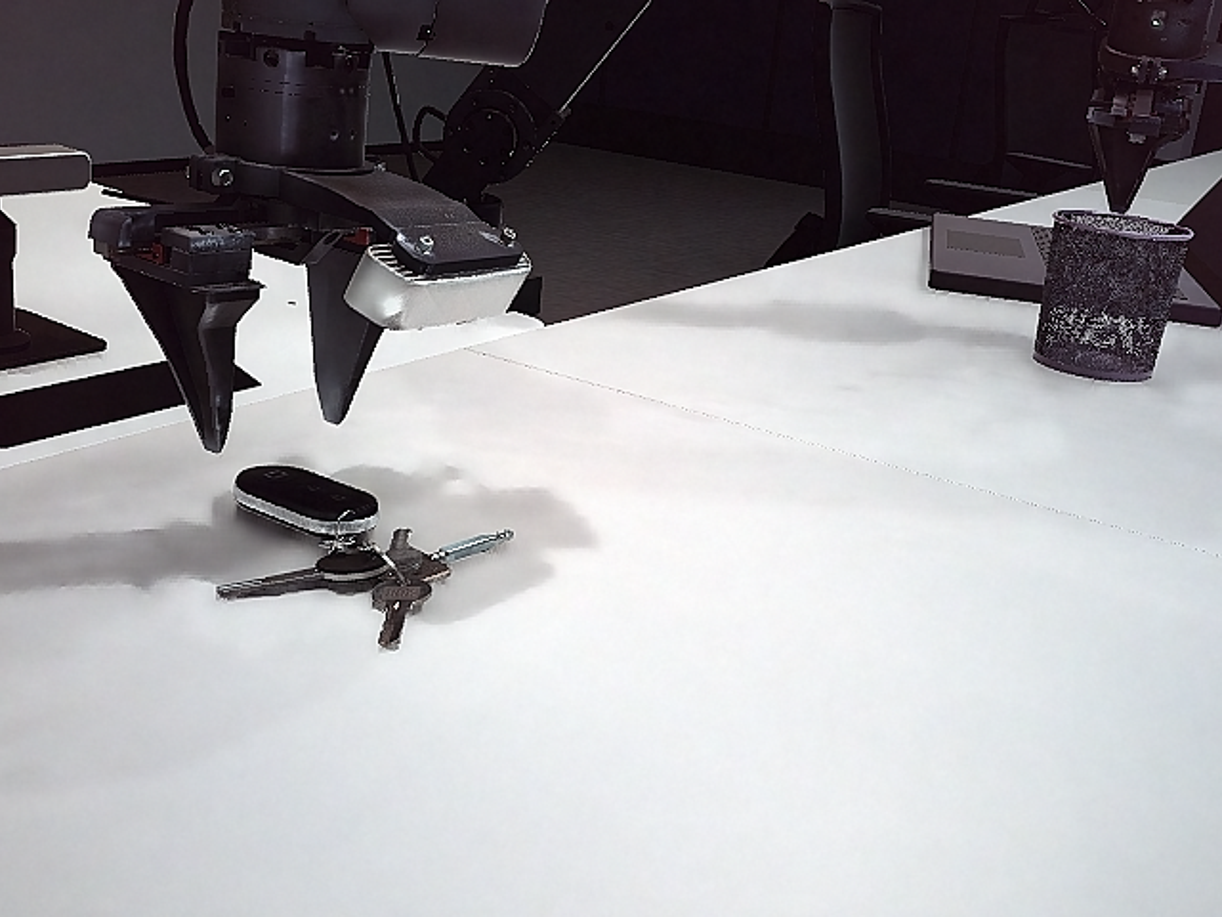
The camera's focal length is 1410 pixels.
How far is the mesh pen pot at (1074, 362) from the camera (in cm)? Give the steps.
True size ≈ 8.3 cm
Opposite edges: (1044, 287), (1170, 305)
Size in the image = √((1170 − 1044)² + (305 − 287)²) = 127 px
Depth = focal length × true size ÷ size in the image = 1410 × 8.3 ÷ 127 = 92.1 cm
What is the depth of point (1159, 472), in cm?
76.1
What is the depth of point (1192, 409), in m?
0.894
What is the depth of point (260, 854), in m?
0.371
